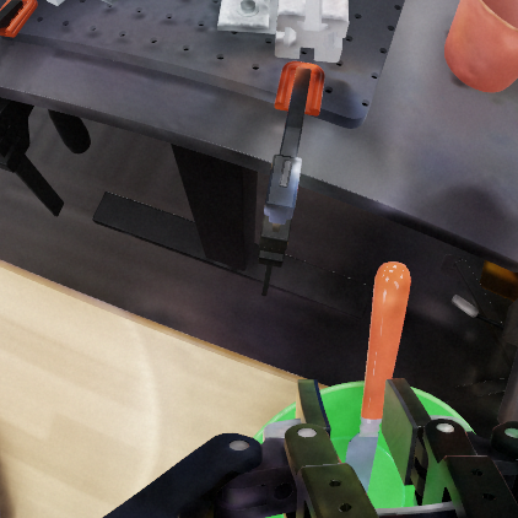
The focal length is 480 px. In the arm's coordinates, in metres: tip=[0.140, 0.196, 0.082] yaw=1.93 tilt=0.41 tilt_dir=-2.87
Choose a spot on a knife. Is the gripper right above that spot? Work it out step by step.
Knife: pixel (382, 318)
Spot straight below the gripper: (315, 400)
Error right in the picture ≈ 0.027 m
Error up in the picture ≈ 0.039 m
Picture right, in the arm's axes = (cos(yaw), sin(yaw)) = (cos(1.93), sin(1.93)) = (-0.352, 0.936)
Picture up, in the arm's axes = (-sin(yaw), cos(yaw)) = (-0.936, -0.352)
Move = error right × picture right + error up × picture up = 0.027 × (-0.352, 0.936) + 0.039 × (-0.936, -0.352) = (-0.046, 0.012) m
Goal = tip + move = (0.140, 0.196) + (-0.046, 0.012) = (0.094, 0.208) m
Length of the move = √((-0.046)² + 0.012²) = 0.048 m
Lined up (within 0.02 m)? 0.048 ≥ 0.02, so no
